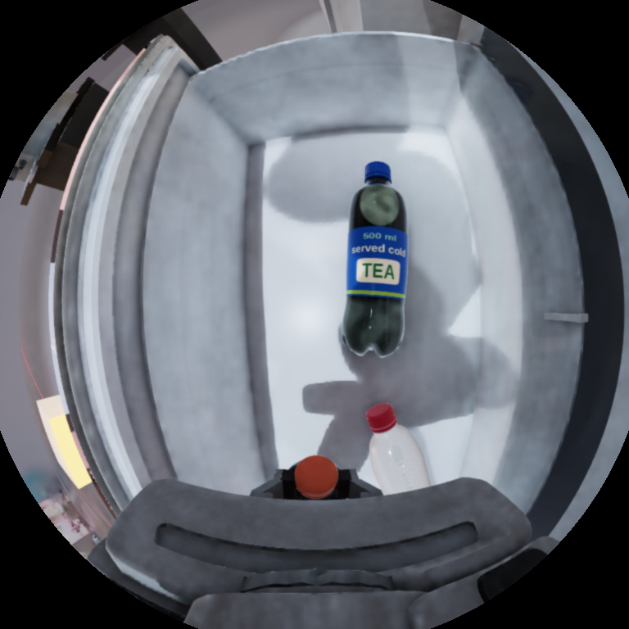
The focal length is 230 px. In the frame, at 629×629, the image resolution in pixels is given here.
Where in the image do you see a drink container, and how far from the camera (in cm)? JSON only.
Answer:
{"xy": [378, 307], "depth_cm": 19.8}

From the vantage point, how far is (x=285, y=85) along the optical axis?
0.178 meters

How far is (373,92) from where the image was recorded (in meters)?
0.187

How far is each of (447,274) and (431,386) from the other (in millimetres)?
136

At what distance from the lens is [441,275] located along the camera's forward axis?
24.2 centimetres

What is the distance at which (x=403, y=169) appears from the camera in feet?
0.800

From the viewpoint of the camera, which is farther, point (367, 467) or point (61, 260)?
point (367, 467)

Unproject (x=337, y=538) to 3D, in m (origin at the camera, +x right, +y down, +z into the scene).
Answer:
(0.010, 0.097, 0.066)

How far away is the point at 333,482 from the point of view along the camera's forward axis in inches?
4.82

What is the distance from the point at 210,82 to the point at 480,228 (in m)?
0.368

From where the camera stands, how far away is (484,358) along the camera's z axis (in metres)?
0.223

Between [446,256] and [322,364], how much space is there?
20.0 cm

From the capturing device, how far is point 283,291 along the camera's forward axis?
27.9cm

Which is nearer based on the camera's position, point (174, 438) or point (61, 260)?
point (61, 260)

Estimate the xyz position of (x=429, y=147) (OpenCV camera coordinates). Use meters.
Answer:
(0.160, -0.231, 0.234)

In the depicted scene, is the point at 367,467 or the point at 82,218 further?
the point at 367,467

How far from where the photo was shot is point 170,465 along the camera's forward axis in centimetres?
15.3

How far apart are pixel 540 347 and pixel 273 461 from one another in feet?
1.170
